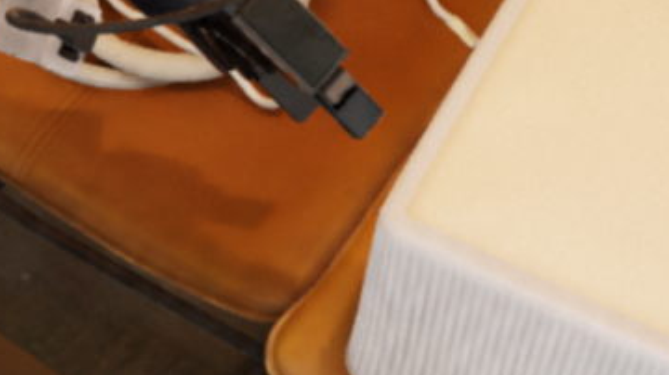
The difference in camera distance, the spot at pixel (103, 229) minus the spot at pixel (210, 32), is 20 centimeters.
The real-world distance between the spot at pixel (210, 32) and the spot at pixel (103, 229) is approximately 25 centimeters.
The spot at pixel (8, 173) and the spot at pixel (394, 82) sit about 26 centimeters from each other.
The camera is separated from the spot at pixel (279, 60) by 100 centimeters.
